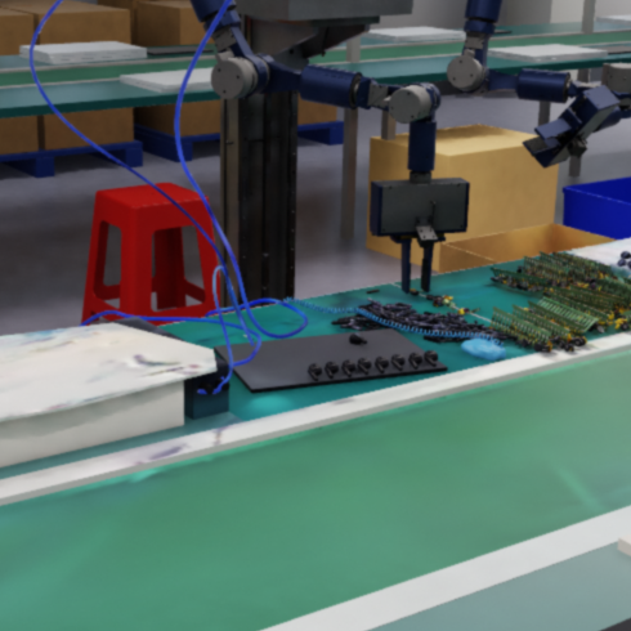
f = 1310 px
Depth of the white sheet at pixel (65, 379) from the viewer? In meters, please. Digits only. -> 1.58
Of the surface at (499, 627) and the circuit strip at pixel (510, 336), which sits deeper in the scene? -> circuit strip at pixel (510, 336)
Which object has the greater depth, the surface at (550, 271) or the surface at (251, 500)? -> surface at (550, 271)
What depth would a depth sensor at the camera report for the surface at (354, 468)? In meters, please. Digits only. -> 1.55
In this photo, does the surface at (420, 536) lie less than 3 m from the point the shot was taken from? -> Yes
